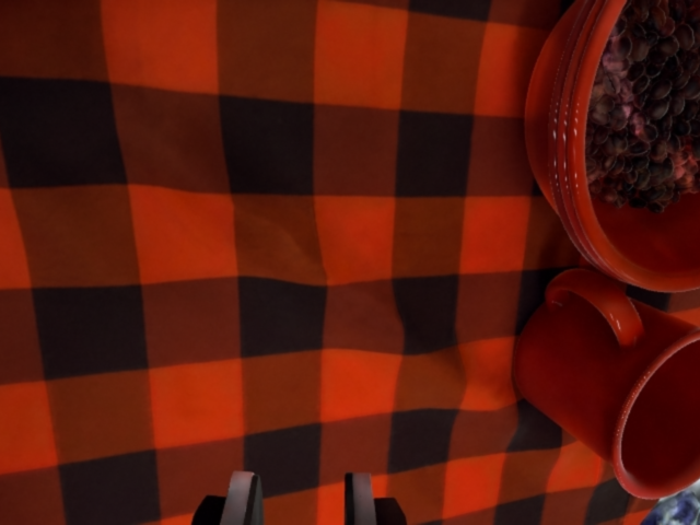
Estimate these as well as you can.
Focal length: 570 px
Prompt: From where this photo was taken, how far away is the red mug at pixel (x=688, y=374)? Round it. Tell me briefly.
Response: Depth: 31 cm.

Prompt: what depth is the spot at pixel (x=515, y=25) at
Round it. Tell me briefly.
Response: 26 cm.

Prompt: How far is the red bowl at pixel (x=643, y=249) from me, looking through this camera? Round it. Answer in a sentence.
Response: That's 28 cm.

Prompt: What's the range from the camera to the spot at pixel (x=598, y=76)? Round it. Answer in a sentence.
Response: It's 25 cm away.

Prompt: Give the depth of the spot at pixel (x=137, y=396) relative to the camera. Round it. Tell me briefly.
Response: Looks like 25 cm.

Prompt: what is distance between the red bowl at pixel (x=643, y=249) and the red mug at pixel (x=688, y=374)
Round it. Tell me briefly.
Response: About 9 cm apart.

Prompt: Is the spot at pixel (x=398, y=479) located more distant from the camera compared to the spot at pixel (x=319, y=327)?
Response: Yes

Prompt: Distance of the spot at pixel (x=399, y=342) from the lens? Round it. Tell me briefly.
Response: About 28 cm from the camera.

